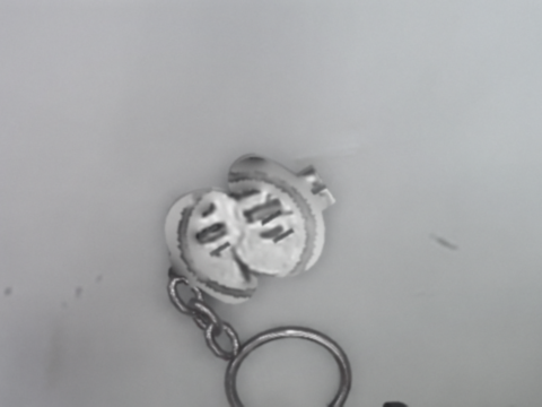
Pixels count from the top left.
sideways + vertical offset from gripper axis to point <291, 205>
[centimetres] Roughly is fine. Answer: The gripper should go 2cm right and 1cm up.
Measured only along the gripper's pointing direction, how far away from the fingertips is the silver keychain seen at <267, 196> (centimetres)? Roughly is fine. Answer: Close to 5cm.
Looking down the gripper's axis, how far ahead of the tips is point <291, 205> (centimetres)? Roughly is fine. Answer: That'd be 5cm.
